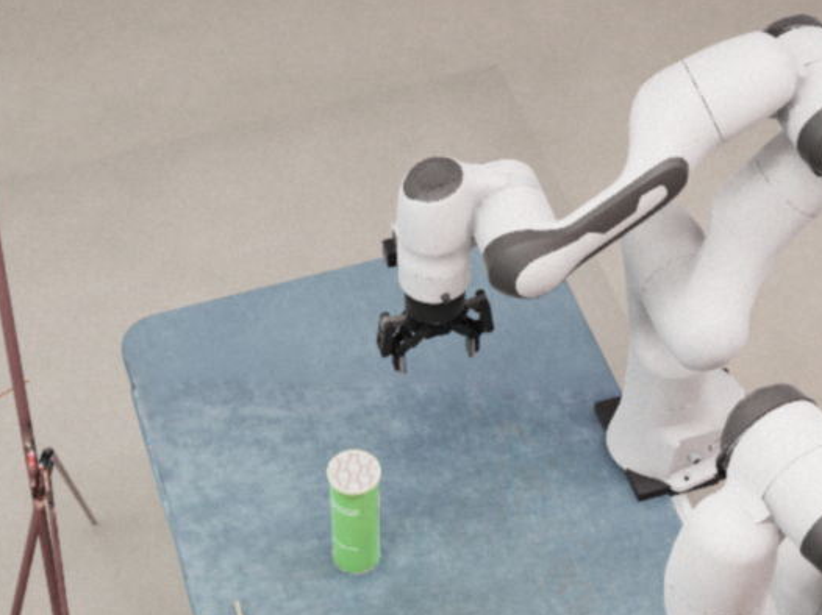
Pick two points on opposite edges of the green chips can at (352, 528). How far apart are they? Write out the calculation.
True span ≈ 6.2 cm
Endpoints: (333, 529), (379, 528)
Apparent span = √((379 - 333)² + (529 - 528)²) = 46 px
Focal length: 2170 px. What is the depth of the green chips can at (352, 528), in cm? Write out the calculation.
Depth = focal length · true span / apparent span = 2170 · 6.2 / 46 = 292.5 cm
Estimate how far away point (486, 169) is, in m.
2.537
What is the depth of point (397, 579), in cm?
294.0
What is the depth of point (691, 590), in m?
2.255
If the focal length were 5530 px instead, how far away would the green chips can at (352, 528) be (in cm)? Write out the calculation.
Depth = focal length · true span / apparent span = 5530 · 6.2 / 46 = 745.3 cm
